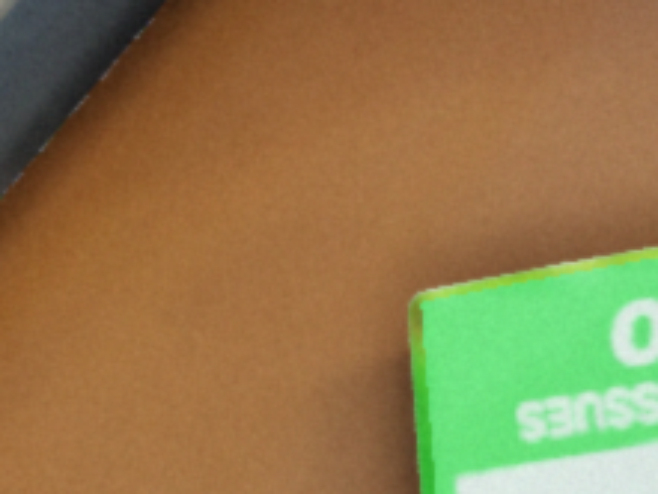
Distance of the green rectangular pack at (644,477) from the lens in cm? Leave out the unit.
13.4
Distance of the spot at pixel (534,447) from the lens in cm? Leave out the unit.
14.1
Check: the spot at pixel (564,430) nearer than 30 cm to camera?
yes
